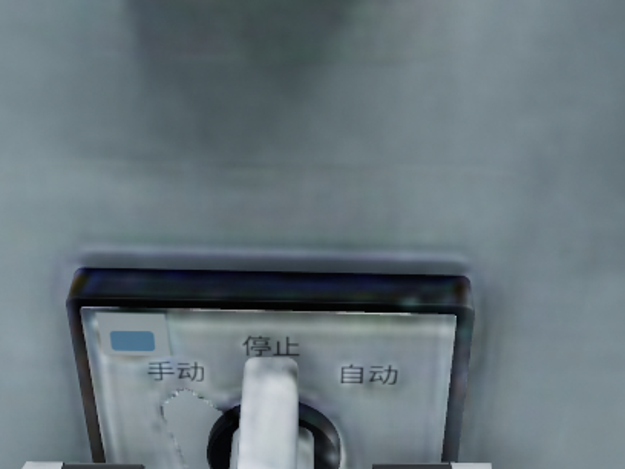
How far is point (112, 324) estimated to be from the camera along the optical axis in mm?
136

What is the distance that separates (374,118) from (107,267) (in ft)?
0.127

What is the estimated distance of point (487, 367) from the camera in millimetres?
148

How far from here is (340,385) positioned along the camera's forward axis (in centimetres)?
14.2

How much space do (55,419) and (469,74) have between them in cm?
7.5

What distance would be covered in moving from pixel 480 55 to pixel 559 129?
0.013 metres

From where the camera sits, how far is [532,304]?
142 mm

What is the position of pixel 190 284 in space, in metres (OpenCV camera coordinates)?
(-0.015, 0.006, 0.137)

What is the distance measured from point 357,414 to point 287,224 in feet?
0.091

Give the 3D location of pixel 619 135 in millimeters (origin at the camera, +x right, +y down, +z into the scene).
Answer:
(35, -11, 127)

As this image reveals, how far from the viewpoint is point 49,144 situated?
129 mm

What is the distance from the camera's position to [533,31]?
12.0 centimetres

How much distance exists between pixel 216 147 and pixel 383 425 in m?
0.043

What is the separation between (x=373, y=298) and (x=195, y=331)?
0.022 metres

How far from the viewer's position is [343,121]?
0.127 metres

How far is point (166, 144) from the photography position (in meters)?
0.129

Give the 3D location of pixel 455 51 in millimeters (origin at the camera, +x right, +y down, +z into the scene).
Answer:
(16, -20, 122)

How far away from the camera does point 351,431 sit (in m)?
0.146
